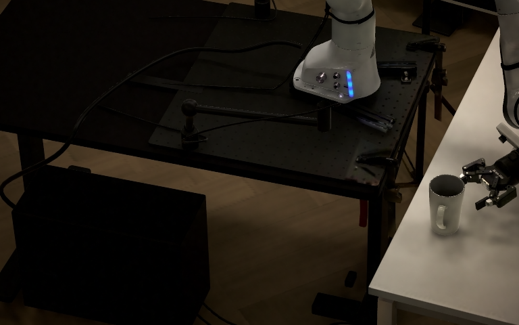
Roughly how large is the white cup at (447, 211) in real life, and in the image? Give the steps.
Real span ~ 14.6 cm
Opposite edges: (447, 174), (447, 234)
Span in the image = 234 - 174 = 60 px
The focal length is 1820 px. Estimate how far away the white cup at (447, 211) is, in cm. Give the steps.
Depth = focal length * real span / span in the image = 1820 * 14.6 / 60 = 442.9 cm
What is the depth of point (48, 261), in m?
5.05
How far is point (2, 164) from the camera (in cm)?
576.1
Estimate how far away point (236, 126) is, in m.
4.63
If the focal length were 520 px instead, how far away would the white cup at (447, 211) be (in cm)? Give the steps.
Depth = focal length * real span / span in the image = 520 * 14.6 / 60 = 126.5 cm
